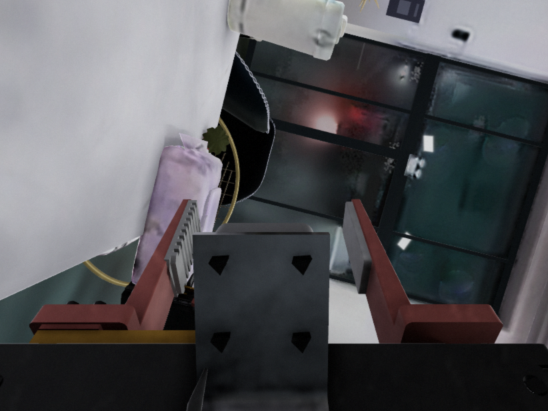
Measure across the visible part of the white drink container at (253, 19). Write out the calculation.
Actual size ≈ 13.4 cm
Edges: (228, 5), (320, 27)
Size in the image = √((320 - 228)² + (27 - 5)²) = 95 px
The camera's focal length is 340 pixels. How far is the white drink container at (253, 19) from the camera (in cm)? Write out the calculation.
Distance from the camera = focal length · actual size / size in the image = 340 · 13.4 / 95 = 48.0 cm
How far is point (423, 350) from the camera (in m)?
0.082
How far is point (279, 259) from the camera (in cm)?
6.8
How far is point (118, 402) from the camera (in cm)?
7.2
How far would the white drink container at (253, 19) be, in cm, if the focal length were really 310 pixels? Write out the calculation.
Distance from the camera = focal length · actual size / size in the image = 310 · 13.4 / 95 = 43.7 cm
